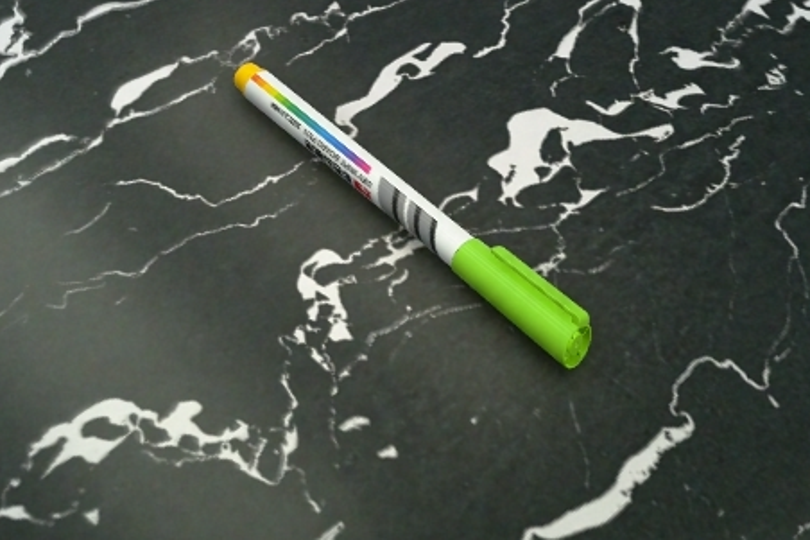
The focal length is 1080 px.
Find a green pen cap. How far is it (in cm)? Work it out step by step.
Position in the image: (549, 307)
Edge pixels: (463, 244), (587, 349)
Span in pixels = √((587 − 463)² + (349 − 244)²) = 162 px
Actual span ≈ 4.2 cm
Distance from the camera = focal length × actual span ÷ span in pixels = 1080 × 4.2 ÷ 162 = 28.0 cm
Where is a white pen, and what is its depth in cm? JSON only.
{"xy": [391, 198], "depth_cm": 29.9}
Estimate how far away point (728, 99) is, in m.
0.331
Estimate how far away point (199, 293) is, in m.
0.294
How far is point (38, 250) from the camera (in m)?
0.307
